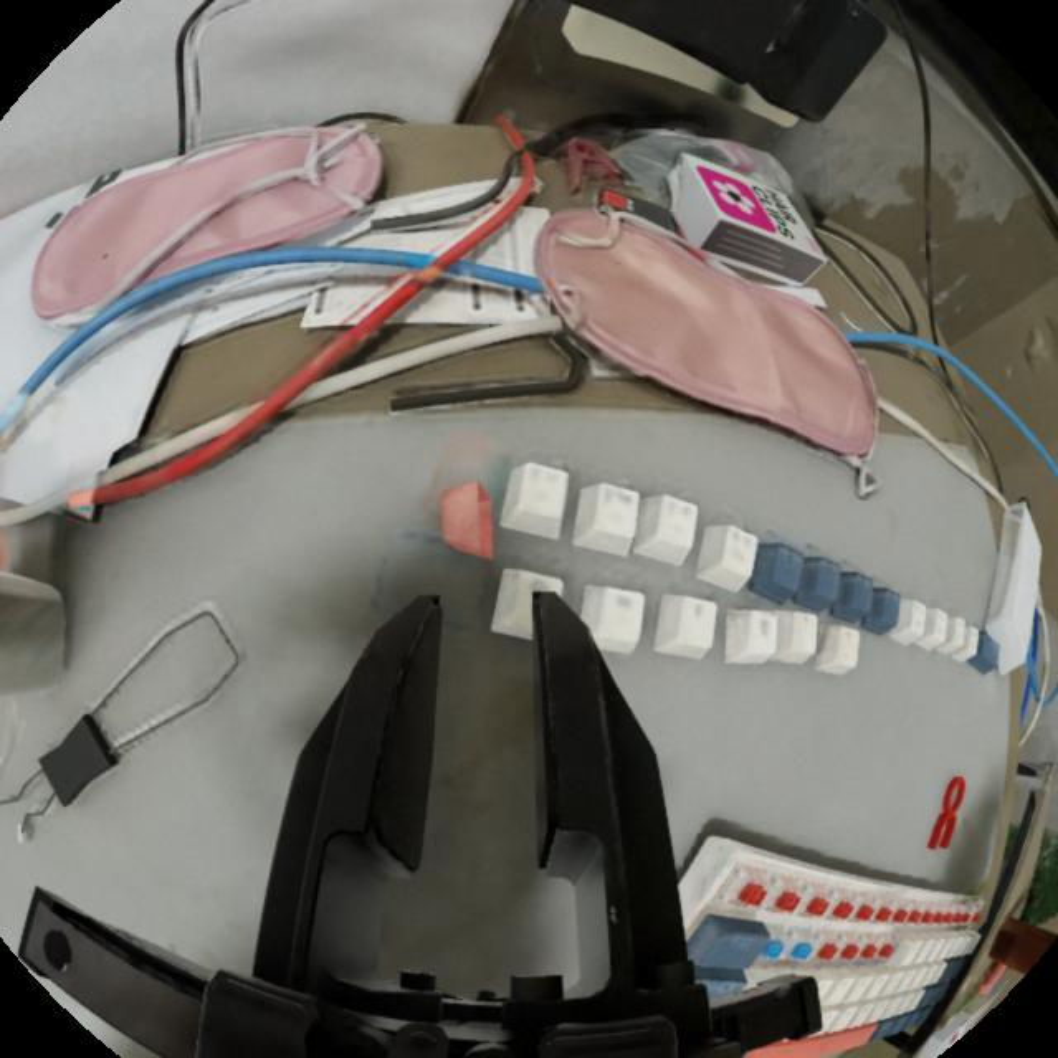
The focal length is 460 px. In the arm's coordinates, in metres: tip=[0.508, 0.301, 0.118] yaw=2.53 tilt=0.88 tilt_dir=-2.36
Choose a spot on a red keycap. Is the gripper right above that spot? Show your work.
Red keycap: at (457, 506)
Where the gripper would land: (477, 609)
Offset right in the image ≈ -0.007 m
Offset up in the image ≈ 0.026 m
Image right, in the arm's axes = (cos(yaw), sin(yaw)) = (cos(2.53), sin(2.53)) = (-0.819, 0.574)
Image up, in the arm's axes = (-sin(yaw), cos(yaw)) = (-0.574, -0.819)
Move = offset right × image right + offset up × image up = -0.007 × (-0.819, 0.574) + 0.026 × (-0.574, -0.819) = (-0.009, -0.025) m
Target = tip + move = (0.508, 0.301) + (-0.009, -0.025) = (0.499, 0.276) m
Length of the move = √((-0.009)² + (-0.025)²) = 0.027 m
Lined up (within 0.02 m)? 0.027 ≥ 0.02, so no
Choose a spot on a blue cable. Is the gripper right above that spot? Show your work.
Blue cable: at (329, 252)
Where the gripper would land: (477, 609)
Offset right in the image ≈ -0.057 m
Offset up in the image ≈ 0.111 m
Image right, in the arm's axes = (cos(yaw), sin(yaw)) = (cos(2.53), sin(2.53)) = (-0.819, 0.574)
Image up, in the arm's axes = (-sin(yaw), cos(yaw)) = (-0.574, -0.819)
Move = offset right × image right + offset up × image up = -0.057 × (-0.819, 0.574) + 0.111 × (-0.574, -0.819) = (-0.017, -0.124) m
Target = tip + move = (0.508, 0.301) + (-0.017, -0.124) = (0.491, 0.177) m
Length of the move = √((-0.017)² + (-0.124)²) = 0.125 m
Lined up (within 0.02 m)? 0.125 ≥ 0.02, so no
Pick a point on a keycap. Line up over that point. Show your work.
Keycap: at (781, 574)
Where the gripper would land: (477, 609)
Offset right in the image ≈ 0.100 m
Offset up in the image ≈ 0.010 m
Image right, in the arm's axes = (cos(yaw), sin(yaw)) = (cos(2.53), sin(2.53)) = (-0.819, 0.574)
Image up, in the arm's axes = (-sin(yaw), cos(yaw)) = (-0.574, -0.819)
Move = offset right × image right + offset up × image up = 0.100 × (-0.819, 0.574) + 0.010 × (-0.574, -0.819) = (-0.088, 0.049) m
Target = tip + move = (0.508, 0.301) + (-0.088, 0.049) = (0.420, 0.350) m
Length of the move = √((-0.088)² + 0.049²) = 0.101 m
Already lined up (within 0.02 m)? 0.101 ≥ 0.02, so no
